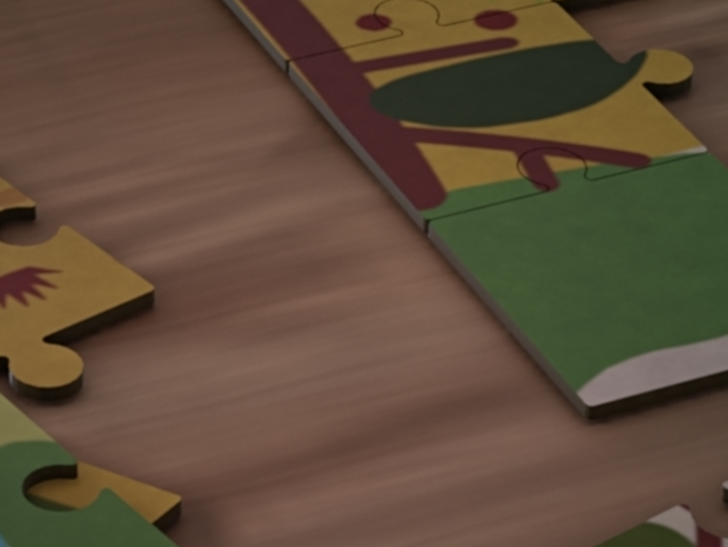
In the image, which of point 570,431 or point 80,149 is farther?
point 80,149

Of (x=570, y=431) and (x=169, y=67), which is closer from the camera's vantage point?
(x=570, y=431)

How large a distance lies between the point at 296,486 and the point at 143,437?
0.03 metres

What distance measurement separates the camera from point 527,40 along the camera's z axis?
64.1 centimetres

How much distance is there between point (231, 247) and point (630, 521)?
0.10 m

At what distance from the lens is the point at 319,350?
0.56m

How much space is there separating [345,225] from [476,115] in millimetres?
37

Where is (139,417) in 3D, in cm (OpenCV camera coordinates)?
(-3.3, 2.1, 55.0)

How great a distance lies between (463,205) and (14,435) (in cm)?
9.5

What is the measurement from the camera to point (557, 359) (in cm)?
55.6

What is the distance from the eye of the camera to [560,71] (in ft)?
2.07

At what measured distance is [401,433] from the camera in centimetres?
54.6

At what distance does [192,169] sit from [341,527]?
10.4cm

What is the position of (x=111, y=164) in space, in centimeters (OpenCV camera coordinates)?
(-4.2, -1.8, 61.3)

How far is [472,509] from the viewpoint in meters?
0.53

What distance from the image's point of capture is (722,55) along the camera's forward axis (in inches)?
25.31

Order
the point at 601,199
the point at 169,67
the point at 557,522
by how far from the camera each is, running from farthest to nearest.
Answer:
the point at 169,67, the point at 601,199, the point at 557,522

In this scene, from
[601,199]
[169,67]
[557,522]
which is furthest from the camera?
[169,67]

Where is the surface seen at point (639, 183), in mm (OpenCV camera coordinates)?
(44, -14, 600)

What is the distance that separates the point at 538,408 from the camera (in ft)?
1.81

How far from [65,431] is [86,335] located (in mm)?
26

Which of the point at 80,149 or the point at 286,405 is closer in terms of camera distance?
the point at 286,405

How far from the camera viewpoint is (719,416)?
549 millimetres
